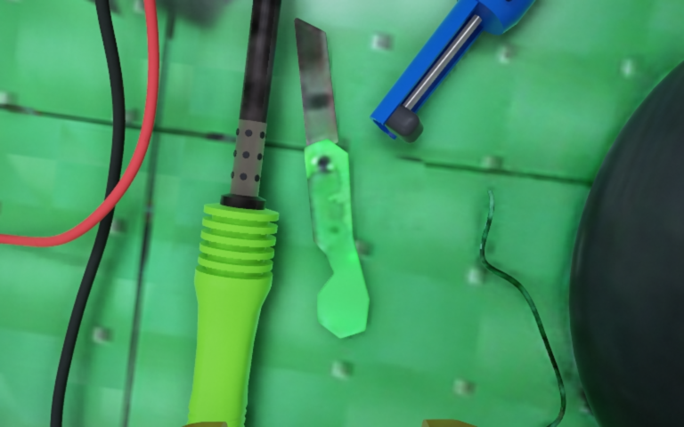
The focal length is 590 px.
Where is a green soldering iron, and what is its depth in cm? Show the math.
Position in the image: (242, 229)
Opposite edges: (204, 209), (278, 216)
Size in the image = sqrt((278 - 204)^2 + (216 - 209)^2) = 74 px
Actual size ≈ 2.5 cm
Depth = focal length * actual size / size in the image = 590 * 2.5 / 74 = 19.9 cm
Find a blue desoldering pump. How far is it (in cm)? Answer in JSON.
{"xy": [415, 81], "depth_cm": 19.9}
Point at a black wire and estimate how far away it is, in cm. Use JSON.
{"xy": [552, 359], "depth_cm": 21.7}
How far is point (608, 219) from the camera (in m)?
0.193
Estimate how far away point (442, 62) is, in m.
0.205
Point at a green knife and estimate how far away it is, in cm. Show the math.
Position in the image: (323, 177)
Opposite edges: (321, 29), (345, 337)
Size in the image = sqrt((345 - 321)^2 + (337 - 29)^2) = 309 px
Actual size ≈ 11.2 cm
Depth = focal length * actual size / size in the image = 590 * 11.2 / 309 = 21.4 cm
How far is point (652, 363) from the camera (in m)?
0.176
